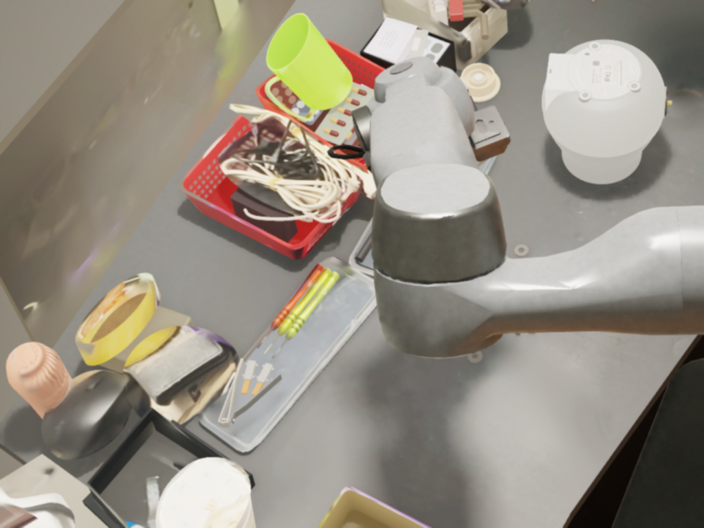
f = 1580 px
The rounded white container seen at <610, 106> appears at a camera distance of 170 centimeters.
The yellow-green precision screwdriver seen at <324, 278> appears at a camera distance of 178 centimeters.
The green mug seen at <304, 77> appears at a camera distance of 183 centimeters.
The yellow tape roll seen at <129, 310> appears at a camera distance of 175 centimeters.
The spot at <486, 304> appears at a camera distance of 105 centimeters.
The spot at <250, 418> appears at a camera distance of 170 centimeters.
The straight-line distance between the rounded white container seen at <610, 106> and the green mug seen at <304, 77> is 36 centimeters.
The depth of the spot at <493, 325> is 106 centimeters.
